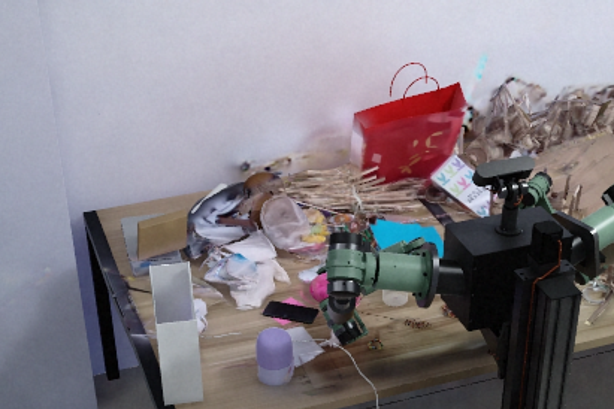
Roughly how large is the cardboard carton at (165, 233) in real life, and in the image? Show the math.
Actual size ≈ 16.8 cm
Opposite edges: (137, 241), (186, 228)
Size in the image = √((186 − 137)² + (241 − 228)²) = 51 px
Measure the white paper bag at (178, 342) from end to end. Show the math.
Actual size ≈ 41.1 cm
Opposite edges: (169, 264), (185, 402)
Size in the image = √((185 − 169)² + (402 − 264)²) = 139 px
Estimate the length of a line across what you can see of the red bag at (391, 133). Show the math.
Actual size ≈ 37.4 cm
Opposite edges: (352, 133), (458, 133)
Size in the image = 458 − 352 = 106 px
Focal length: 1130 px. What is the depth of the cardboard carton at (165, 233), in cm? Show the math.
Distance = focal length × actual size ÷ size in the image = 1130 × 16.8 ÷ 51 = 372.2 cm
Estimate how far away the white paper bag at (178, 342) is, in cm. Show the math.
Distance = focal length × actual size ÷ size in the image = 1130 × 41.1 ÷ 139 = 334.1 cm
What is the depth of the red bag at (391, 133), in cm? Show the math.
Distance = focal length × actual size ÷ size in the image = 1130 × 37.4 ÷ 106 = 398.7 cm
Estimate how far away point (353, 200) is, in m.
3.98
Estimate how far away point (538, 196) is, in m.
3.24
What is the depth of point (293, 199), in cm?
390.5
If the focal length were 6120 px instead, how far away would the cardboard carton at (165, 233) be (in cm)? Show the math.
Distance = focal length × actual size ÷ size in the image = 6120 × 16.8 ÷ 51 = 2016.0 cm
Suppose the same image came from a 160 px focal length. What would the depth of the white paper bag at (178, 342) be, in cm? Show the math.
Distance = focal length × actual size ÷ size in the image = 160 × 41.1 ÷ 139 = 47.3 cm
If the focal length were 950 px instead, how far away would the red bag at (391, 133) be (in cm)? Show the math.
Distance = focal length × actual size ÷ size in the image = 950 × 37.4 ÷ 106 = 335.2 cm
